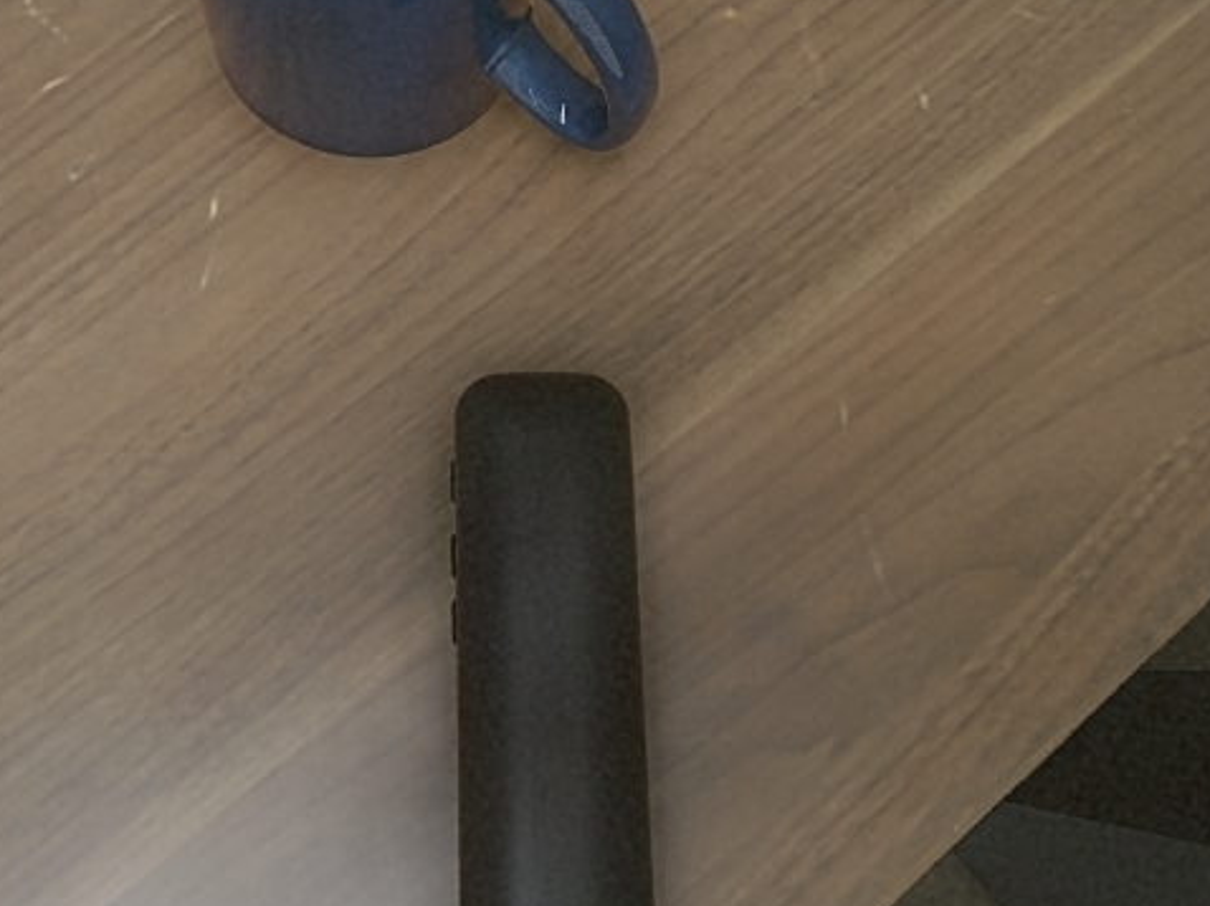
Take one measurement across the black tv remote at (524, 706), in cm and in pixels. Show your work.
Real size: about 4.1 cm
Edge pixels: (456, 708), (645, 703)
Apparent size = sqrt((645 - 456)^2 + (708 - 703)^2) = 189 px
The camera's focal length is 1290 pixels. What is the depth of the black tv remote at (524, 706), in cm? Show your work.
Distance from the camera = focal length * real size / apparent size = 1290 * 4.1 / 189 = 28.0 cm
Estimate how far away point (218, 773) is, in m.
0.287
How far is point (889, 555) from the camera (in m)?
0.308
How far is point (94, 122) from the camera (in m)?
0.327
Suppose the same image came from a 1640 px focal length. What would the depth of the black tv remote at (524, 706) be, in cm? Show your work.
Distance from the camera = focal length * real size / apparent size = 1640 * 4.1 / 189 = 35.6 cm
